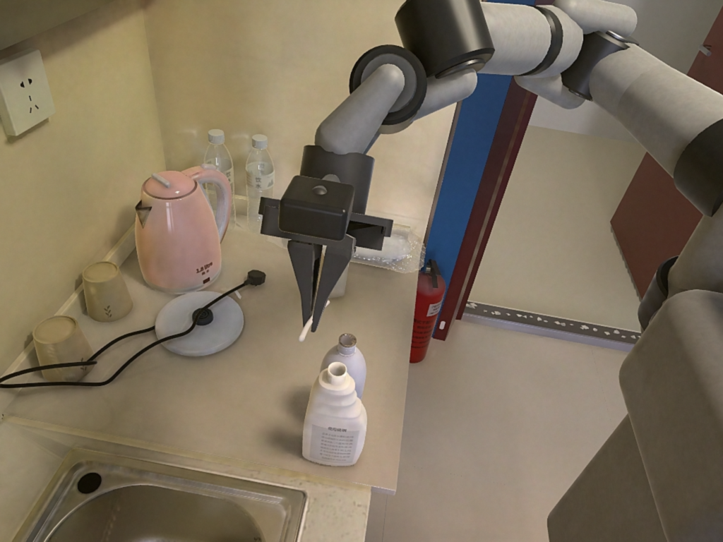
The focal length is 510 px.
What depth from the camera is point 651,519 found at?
0.44 meters

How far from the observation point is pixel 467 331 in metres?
2.18

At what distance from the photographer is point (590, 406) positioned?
1.95 m

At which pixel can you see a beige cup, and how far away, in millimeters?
(100,294), 899 millimeters

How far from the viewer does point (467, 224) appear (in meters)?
1.76

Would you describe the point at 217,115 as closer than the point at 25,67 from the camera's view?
No

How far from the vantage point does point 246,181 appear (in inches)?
43.29

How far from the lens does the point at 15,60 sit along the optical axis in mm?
670

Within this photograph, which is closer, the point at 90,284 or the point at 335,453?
the point at 335,453

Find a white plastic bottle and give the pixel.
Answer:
(326, 423)

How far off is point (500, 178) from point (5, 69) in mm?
1414

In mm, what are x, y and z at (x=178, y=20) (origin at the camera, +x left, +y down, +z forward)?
(351, -483, 982)

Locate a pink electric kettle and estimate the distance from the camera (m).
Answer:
[164, 226], 0.918 m

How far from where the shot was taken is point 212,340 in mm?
907

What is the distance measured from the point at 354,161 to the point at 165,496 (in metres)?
0.62

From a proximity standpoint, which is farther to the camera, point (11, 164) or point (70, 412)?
point (70, 412)

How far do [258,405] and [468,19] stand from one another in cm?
66.8

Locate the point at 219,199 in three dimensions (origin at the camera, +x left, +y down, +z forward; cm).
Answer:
(29.4, -14.8, 105.6)

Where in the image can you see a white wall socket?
[32, 104]

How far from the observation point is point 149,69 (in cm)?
104.6

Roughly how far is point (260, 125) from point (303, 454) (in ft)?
2.25
